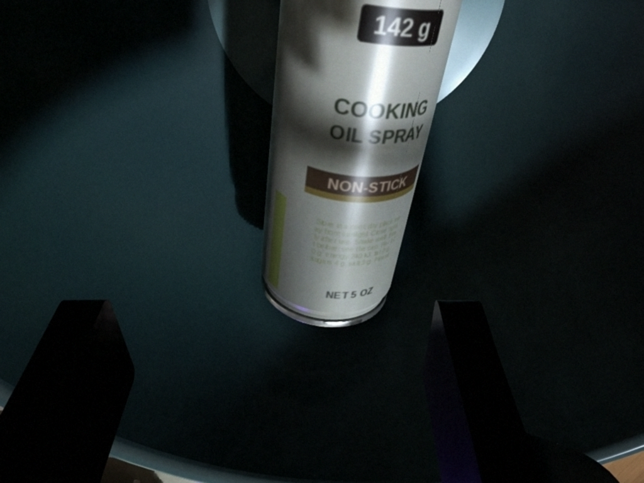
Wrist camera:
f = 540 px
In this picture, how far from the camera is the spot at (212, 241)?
23.2cm

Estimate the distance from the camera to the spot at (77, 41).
19.6cm

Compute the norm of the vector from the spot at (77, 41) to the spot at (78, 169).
4.6cm

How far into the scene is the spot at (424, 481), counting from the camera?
19.1cm

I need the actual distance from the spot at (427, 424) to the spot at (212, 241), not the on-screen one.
11.5cm

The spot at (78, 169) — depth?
20.4cm

